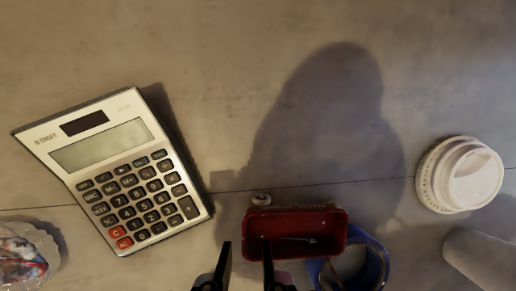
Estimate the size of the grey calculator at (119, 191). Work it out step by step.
True size ≈ 14.6 cm
Edge pixels: (77, 105), (148, 248)
Apparent size = √((148 − 77)² + (248 − 105)²) = 160 px
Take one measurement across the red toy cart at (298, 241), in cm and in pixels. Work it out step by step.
True size ≈ 10.3 cm
Edge pixels: (241, 236), (345, 245)
Apparent size = √((345 − 241)² + (245 − 236)²) = 104 px
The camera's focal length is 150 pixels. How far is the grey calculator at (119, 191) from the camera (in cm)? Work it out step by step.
Distance = focal length × true size ÷ apparent size = 150 × 14.6 ÷ 160 = 13.7 cm
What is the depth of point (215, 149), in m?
0.168
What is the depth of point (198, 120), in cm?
16.3
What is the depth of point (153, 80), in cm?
15.3
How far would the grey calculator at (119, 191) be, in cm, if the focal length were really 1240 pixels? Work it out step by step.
Distance = focal length × true size ÷ apparent size = 1240 × 14.6 ÷ 160 = 113.2 cm
